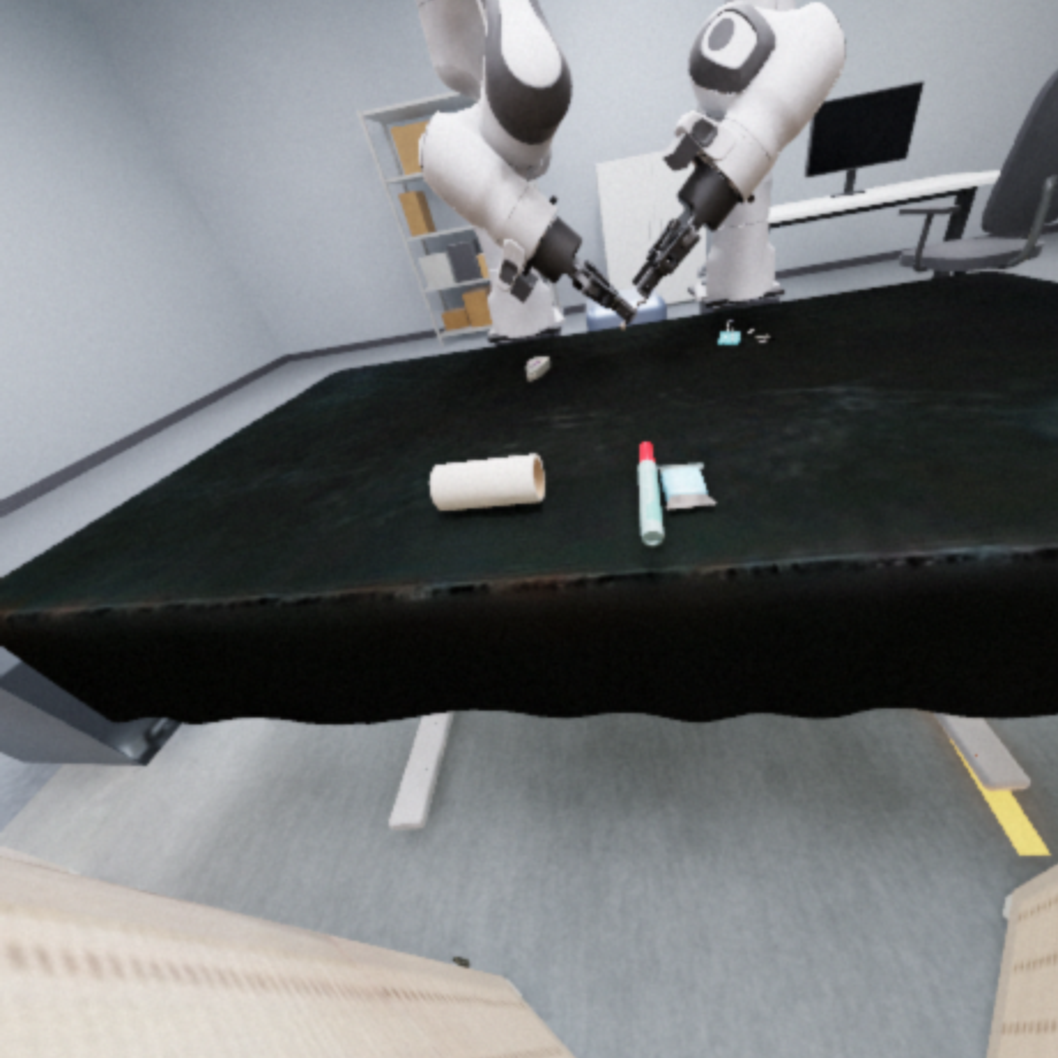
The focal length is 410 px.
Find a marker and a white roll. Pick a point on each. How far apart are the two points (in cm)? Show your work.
Marker: pixel (647, 500), depth ≈ 34.7 cm
White roll: pixel (472, 477), depth ≈ 37.8 cm
Offset across the image ≈ 15.9 cm
Depth offset = 37.8 - 34.7 = 3.1 cm
Total distance = √(offset across the image² + depth offset²) = √(15.9² + 3.1²) = 16.2 cm
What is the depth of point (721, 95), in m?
0.513
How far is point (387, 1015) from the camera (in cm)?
29.2
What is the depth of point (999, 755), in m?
0.747
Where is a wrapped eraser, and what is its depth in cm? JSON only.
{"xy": [675, 481], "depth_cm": 37.0}
